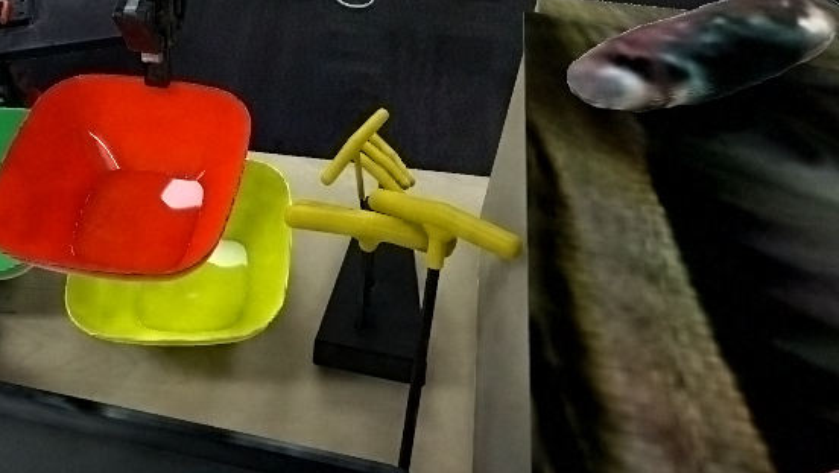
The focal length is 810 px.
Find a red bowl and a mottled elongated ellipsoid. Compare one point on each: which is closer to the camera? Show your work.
Red bowl: pixel (140, 166), depth ≈ 75.8 cm
Mottled elongated ellipsoid: pixel (777, 38), depth ≈ 55.0 cm
Depths: 55.0 < 75.8
Closer to the camera: mottled elongated ellipsoid
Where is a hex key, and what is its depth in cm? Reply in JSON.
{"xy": [462, 227], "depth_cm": 57.0}
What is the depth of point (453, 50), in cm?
229.7
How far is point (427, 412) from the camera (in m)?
0.730
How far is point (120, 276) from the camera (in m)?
0.604
